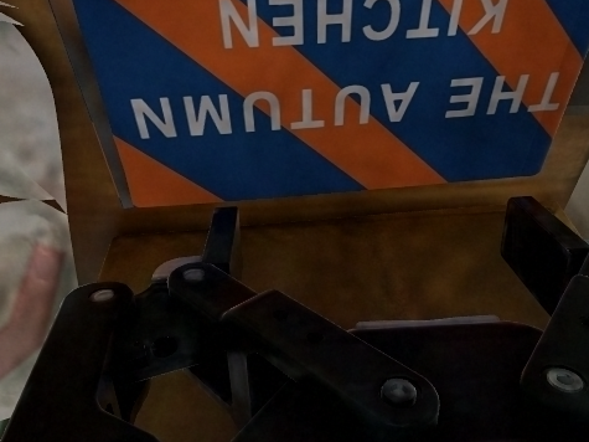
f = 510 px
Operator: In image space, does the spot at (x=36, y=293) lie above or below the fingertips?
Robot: below
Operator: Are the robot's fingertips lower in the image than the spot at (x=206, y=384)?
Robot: no
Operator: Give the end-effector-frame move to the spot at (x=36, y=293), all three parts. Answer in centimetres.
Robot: 12.6 cm to the left; 3.8 cm down; 1.7 cm forward
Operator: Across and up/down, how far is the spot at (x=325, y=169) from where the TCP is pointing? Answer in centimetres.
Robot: 1.4 cm to the left; 1.2 cm up
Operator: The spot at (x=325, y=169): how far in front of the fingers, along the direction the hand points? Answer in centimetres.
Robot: 1.0 cm
